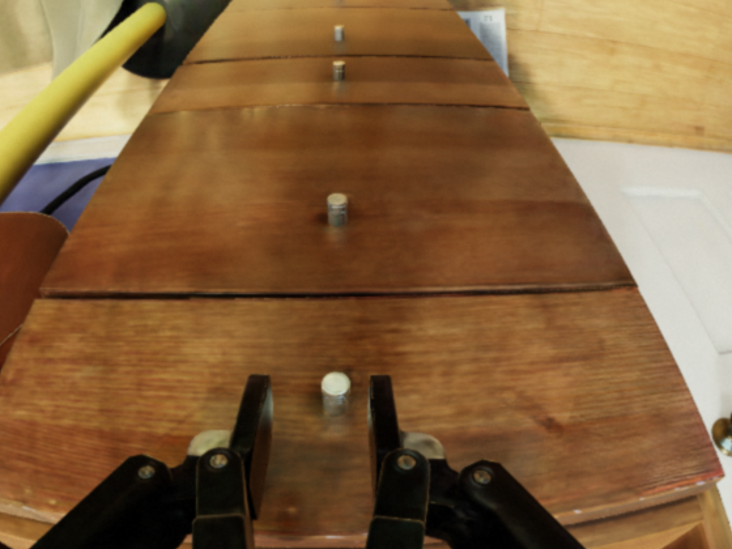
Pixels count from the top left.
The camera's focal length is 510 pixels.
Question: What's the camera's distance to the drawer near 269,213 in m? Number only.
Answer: 0.308

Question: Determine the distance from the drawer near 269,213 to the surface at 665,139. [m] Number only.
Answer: 1.374

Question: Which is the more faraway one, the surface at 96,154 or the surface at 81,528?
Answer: surface at 96,154

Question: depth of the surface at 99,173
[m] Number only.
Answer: 1.007

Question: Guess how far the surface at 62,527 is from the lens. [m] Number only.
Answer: 0.090

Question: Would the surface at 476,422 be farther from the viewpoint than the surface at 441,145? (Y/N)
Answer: N.

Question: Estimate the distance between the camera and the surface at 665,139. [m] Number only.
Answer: 1.259

